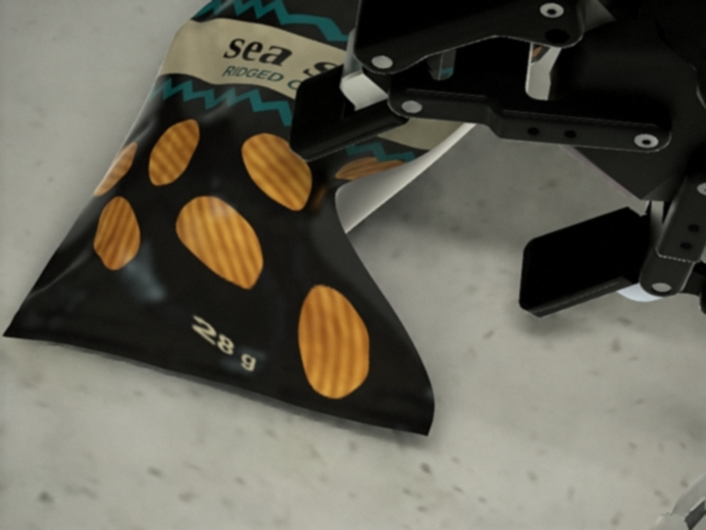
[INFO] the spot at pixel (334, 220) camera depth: 731 millimeters
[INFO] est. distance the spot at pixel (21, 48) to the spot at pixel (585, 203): 180 millimeters
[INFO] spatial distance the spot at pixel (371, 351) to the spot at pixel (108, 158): 120 millimeters
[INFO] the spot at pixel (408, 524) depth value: 739 millimeters
